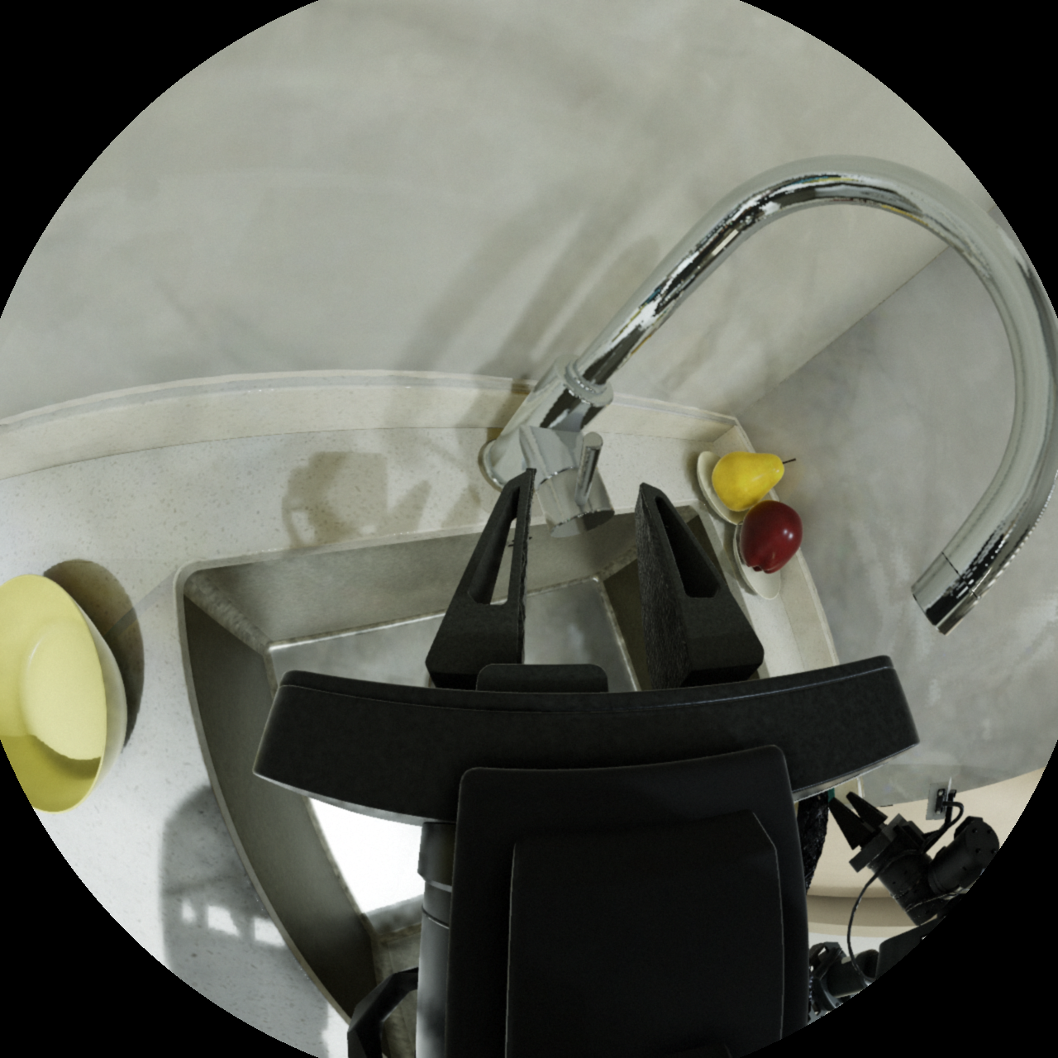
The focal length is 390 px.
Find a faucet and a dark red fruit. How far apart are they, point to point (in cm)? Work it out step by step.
Faucet: at (566, 510), depth ≈ 22.8 cm
Dark red fruit: at (758, 540), depth ≈ 38.4 cm
Difference in the image plane ≈ 23.4 cm
Depth difference = 38.4 − 22.8 = 15.6 cm
Total distance = √(difference in the image plane² + depth difference²) = √(23.4² + 15.6²) = 28.1 cm
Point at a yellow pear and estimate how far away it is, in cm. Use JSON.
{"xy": [737, 474], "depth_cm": 40.8}
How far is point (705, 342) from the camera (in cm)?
30.5
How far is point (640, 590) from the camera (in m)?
0.101
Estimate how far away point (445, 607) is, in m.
0.437
